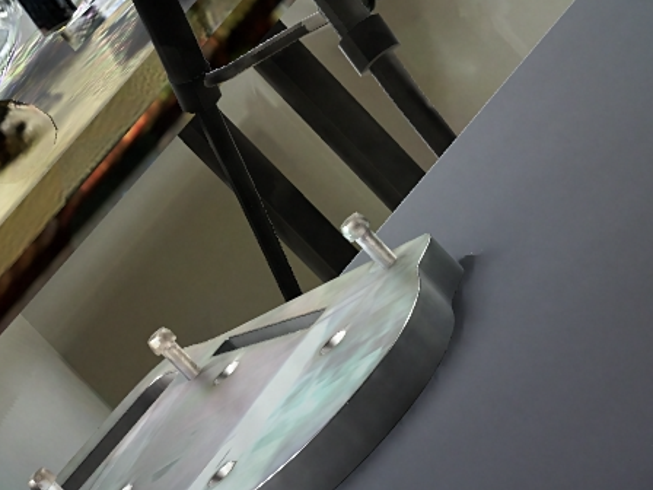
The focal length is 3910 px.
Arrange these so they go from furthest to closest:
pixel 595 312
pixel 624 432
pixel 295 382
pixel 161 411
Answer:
pixel 161 411 → pixel 295 382 → pixel 595 312 → pixel 624 432

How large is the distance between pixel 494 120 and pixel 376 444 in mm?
283

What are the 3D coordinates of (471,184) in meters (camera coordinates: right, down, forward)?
(0.059, -0.025, 1.601)

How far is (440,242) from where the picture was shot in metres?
1.565

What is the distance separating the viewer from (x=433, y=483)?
1.325m

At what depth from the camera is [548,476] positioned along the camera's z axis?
4.072 feet

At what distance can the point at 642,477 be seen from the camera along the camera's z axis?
1175 mm

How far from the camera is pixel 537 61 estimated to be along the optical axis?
1.680 meters

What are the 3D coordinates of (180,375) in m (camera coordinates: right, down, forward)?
(-0.061, 0.054, 1.629)

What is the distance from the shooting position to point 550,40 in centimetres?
169.3

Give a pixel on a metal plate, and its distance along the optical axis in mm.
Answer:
(235, 474), 1441 mm

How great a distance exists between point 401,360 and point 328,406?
3.1 cm

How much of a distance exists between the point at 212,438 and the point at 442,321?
4.54 inches

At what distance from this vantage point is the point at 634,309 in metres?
1.308

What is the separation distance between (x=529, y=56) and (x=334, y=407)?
0.331 metres

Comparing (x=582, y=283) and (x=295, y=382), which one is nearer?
(x=582, y=283)

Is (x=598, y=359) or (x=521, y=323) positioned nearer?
(x=598, y=359)

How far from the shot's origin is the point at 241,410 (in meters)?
1.508
